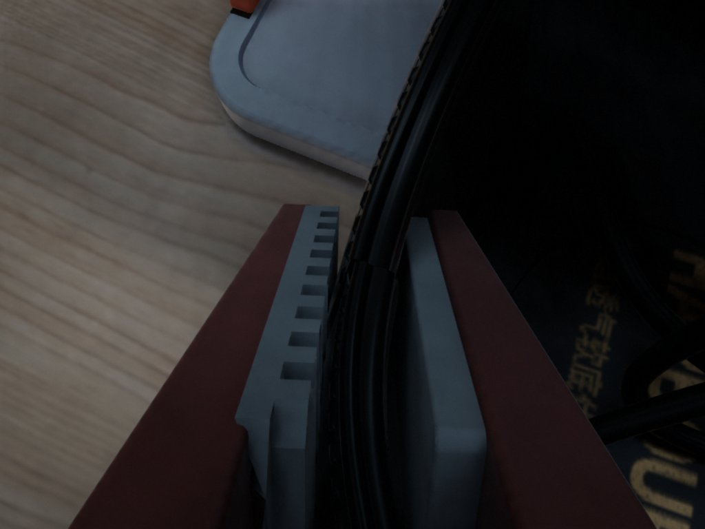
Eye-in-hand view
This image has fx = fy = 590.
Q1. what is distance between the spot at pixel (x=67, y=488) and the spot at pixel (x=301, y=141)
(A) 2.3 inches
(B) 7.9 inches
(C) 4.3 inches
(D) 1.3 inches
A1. C

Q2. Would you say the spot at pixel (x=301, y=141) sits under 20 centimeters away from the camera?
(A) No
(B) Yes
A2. B

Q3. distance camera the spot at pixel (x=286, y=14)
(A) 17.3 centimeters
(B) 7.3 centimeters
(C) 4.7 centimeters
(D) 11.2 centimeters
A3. A

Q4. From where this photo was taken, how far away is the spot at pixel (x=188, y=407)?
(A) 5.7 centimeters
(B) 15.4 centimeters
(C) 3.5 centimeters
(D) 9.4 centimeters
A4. C

